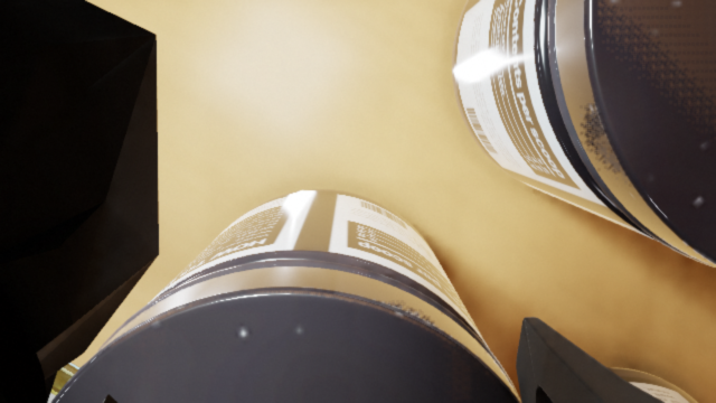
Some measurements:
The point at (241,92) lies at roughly 11.8 in from the camera.
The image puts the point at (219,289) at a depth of 5.3 in.
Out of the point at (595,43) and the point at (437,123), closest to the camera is the point at (595,43).
